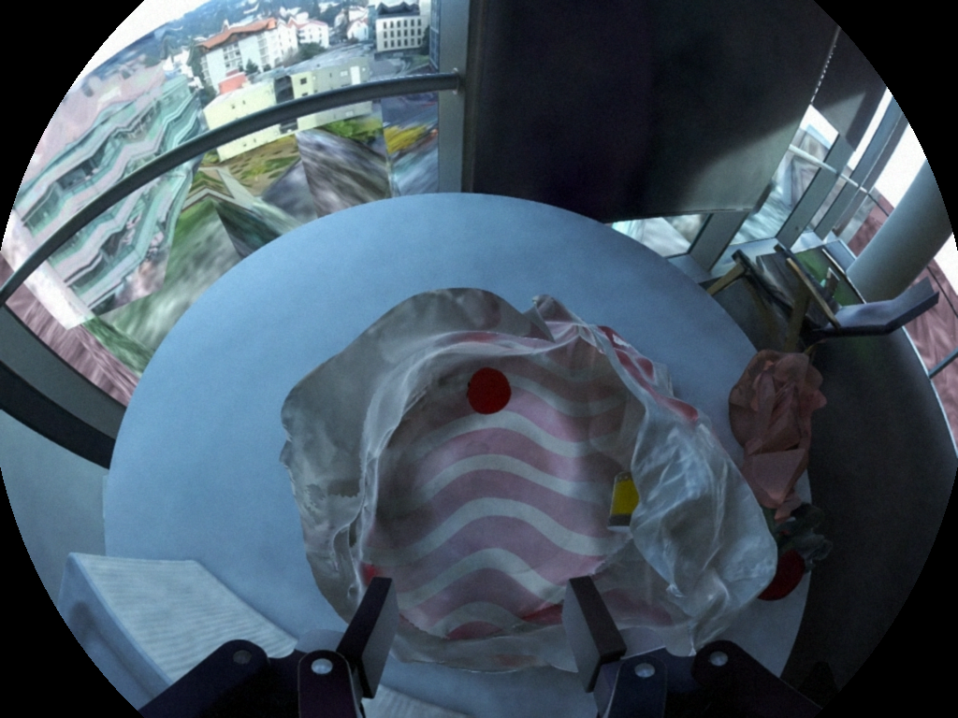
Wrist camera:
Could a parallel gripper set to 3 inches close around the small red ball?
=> Yes
